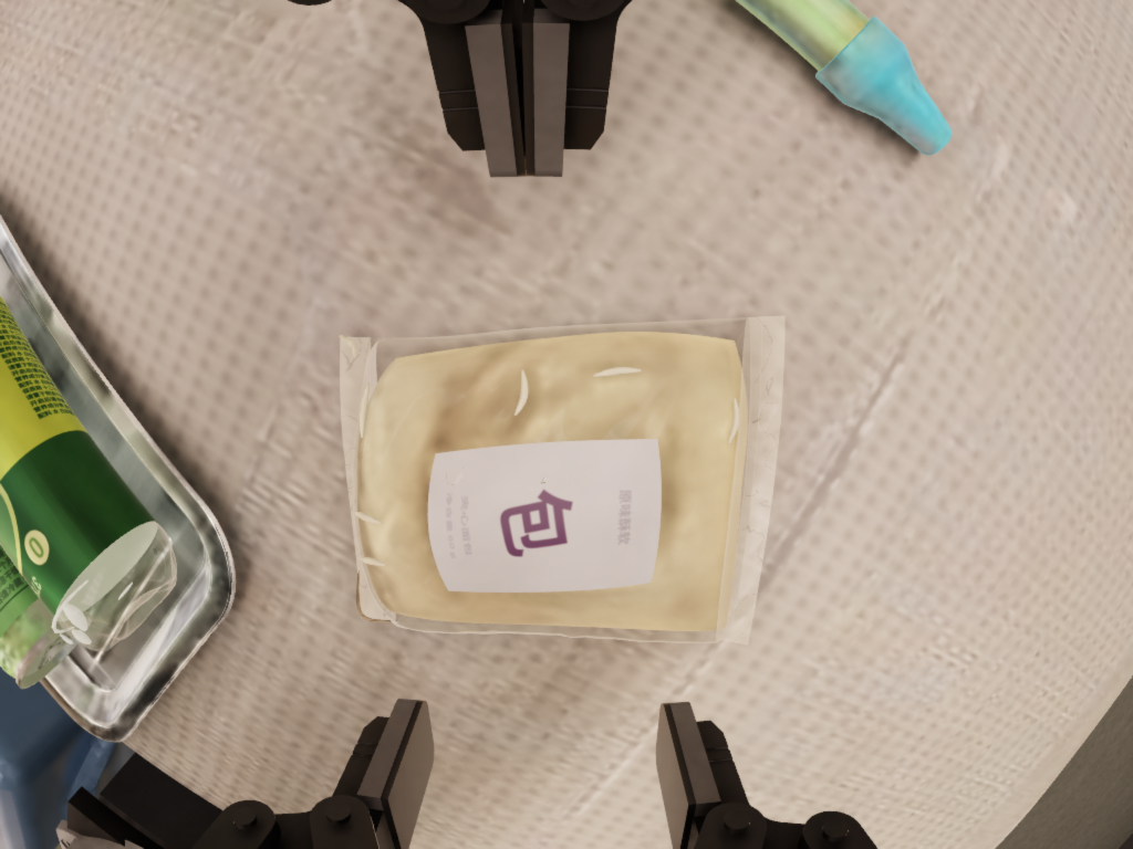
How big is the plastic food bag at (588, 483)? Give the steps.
True span ≈ 13.1 cm
Opposite edges: (347, 487), (774, 480)
Span in the image = √((774 − 347)² + (487 − 480)²) = 427 px
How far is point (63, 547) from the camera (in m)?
0.14
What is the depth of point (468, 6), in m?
0.06
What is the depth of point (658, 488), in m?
0.15
